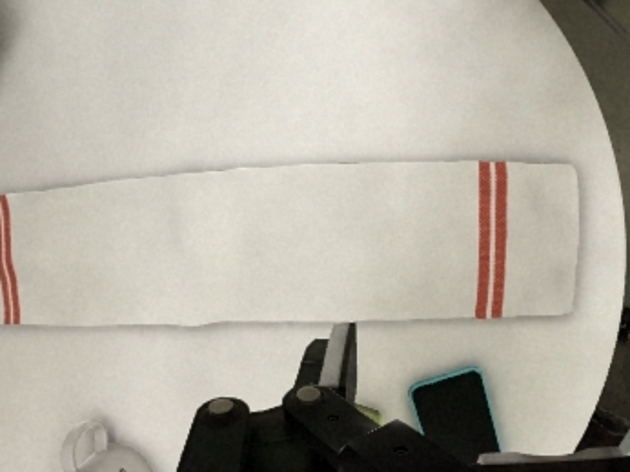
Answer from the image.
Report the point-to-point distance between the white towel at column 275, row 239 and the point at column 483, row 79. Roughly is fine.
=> 0.24 meters.
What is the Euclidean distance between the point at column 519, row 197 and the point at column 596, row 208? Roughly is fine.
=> 0.08 meters.
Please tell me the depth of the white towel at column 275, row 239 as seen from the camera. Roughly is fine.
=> 0.47 meters.
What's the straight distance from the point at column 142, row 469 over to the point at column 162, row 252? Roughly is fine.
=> 0.23 meters.
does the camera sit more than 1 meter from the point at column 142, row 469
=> Nope.
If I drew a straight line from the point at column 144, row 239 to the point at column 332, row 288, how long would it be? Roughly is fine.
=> 0.19 meters.
